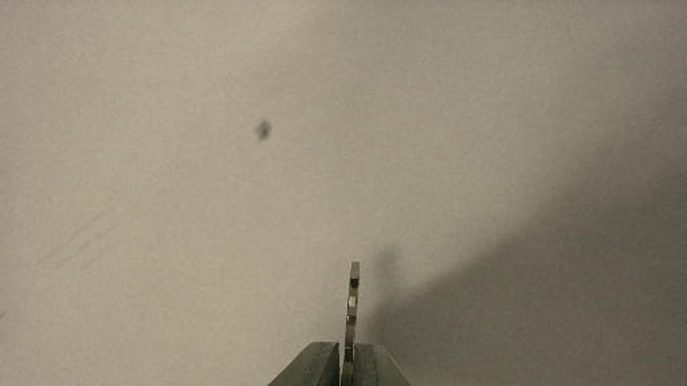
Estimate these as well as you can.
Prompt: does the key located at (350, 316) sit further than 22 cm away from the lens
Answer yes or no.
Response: no

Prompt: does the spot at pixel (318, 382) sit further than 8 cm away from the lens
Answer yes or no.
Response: yes

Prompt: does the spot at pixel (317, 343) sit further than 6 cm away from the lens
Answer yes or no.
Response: yes

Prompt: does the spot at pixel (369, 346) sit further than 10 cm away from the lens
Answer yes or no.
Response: yes

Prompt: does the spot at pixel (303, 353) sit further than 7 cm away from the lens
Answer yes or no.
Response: yes

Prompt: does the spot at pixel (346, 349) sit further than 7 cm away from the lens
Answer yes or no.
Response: yes

